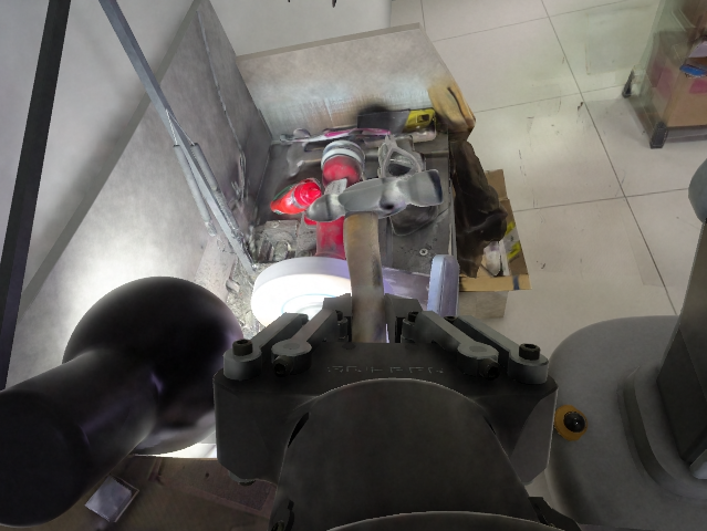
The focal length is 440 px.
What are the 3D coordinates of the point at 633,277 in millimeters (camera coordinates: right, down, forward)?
(862, 36, 1357)

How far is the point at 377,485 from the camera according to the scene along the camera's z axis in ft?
0.201

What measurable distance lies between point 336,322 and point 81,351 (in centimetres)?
18.2

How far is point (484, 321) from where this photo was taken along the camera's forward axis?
1.388 m

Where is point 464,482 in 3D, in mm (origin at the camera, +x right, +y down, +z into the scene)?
(16, 31, 62)

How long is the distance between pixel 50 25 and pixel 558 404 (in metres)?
1.035

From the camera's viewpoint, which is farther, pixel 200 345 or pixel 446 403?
pixel 200 345

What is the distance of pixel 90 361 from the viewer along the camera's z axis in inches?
8.92

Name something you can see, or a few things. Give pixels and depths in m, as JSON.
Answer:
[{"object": "small grey block", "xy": [118, 490], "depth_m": 0.249}, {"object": "ball peen hammer", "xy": [365, 277], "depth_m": 0.234}]

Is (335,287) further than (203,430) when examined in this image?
Yes

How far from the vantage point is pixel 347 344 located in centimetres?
14.1

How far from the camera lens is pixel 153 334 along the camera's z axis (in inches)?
10.36

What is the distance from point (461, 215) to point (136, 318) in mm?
592

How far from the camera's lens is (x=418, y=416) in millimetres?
78

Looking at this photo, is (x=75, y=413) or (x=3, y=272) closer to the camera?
(x=75, y=413)

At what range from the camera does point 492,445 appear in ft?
0.260

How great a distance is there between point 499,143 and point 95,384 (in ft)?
6.012

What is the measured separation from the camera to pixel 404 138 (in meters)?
0.568
